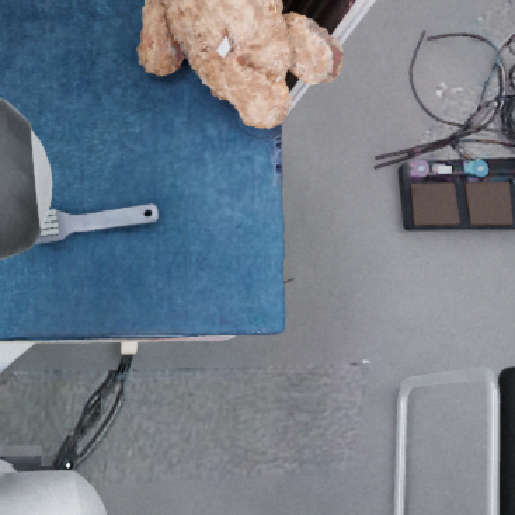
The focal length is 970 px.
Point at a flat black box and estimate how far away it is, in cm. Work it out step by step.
Location: (435, 195)
Edges: (484, 161), (485, 229)
Apparent size = √((485 - 484)² + (229 - 161)²) = 68 px
Physical size ≈ 15.3 cm
Distance from the camera = focal length · physical size / apparent size = 970 · 15.3 / 68 = 218.2 cm
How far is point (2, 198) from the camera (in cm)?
59.4
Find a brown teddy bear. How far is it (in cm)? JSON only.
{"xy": [243, 11], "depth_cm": 116.9}
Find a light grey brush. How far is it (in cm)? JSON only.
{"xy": [59, 222], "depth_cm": 116.9}
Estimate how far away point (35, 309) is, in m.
1.151
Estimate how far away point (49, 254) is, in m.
1.171
